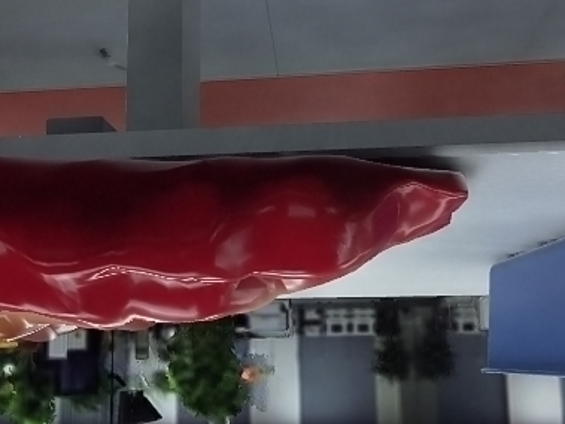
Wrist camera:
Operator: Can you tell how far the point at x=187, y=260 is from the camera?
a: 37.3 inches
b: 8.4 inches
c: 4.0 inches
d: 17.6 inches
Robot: b
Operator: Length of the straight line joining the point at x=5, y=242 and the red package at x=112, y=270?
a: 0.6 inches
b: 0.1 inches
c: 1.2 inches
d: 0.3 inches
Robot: c
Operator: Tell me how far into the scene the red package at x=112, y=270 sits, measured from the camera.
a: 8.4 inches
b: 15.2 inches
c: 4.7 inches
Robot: a
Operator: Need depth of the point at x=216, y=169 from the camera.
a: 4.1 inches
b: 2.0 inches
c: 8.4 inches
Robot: c
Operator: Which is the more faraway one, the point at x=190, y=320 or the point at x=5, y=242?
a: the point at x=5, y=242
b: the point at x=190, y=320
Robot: b
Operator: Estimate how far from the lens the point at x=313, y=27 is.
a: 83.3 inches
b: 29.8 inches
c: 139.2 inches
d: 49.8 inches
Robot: a
